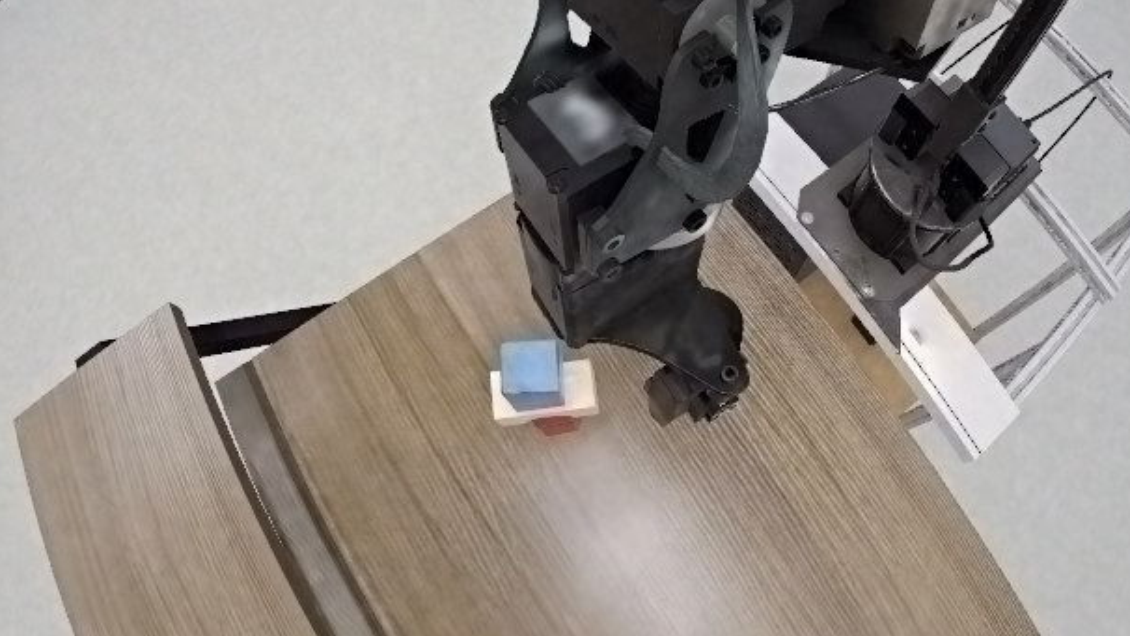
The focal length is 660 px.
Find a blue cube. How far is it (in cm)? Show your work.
Location: (536, 368)
Endpoints: (500, 372), (563, 372)
Apparent size = 563 - 500 = 63 px
Physical size ≈ 3.2 cm
Depth = focal length · physical size / apparent size = 660 · 3.2 / 63 = 33.5 cm
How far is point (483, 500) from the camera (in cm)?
46.1
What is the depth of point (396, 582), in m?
0.447
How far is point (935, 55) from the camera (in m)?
0.113
